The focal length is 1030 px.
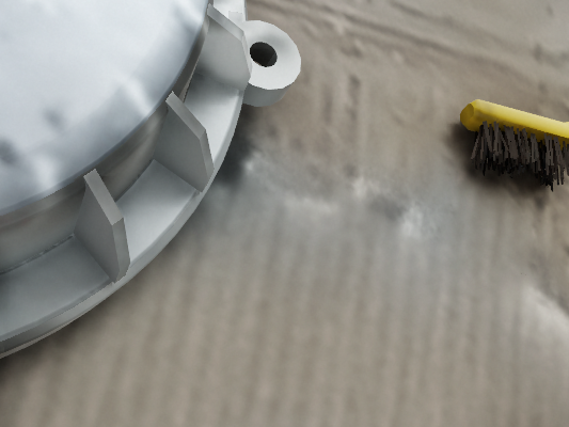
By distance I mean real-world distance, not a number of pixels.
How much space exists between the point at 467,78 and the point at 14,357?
151 millimetres

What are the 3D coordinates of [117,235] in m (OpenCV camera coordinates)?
(-0.032, 0.004, 0.197)

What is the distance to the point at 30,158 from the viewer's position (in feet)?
0.608

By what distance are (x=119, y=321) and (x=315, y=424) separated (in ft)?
0.162

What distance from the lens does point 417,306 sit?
0.826 feet

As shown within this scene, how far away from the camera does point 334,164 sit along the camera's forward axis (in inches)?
10.27

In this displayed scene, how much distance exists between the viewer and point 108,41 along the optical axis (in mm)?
200

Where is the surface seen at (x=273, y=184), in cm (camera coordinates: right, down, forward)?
(-0.3, -0.7, 25.2)

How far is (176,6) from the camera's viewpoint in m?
0.212

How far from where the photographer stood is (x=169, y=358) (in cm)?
22.2

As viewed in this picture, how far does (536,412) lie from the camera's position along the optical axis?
25.1cm

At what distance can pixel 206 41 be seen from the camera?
0.226 metres

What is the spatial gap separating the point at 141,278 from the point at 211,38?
0.181ft

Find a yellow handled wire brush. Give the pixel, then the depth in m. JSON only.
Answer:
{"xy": [508, 144], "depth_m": 0.274}
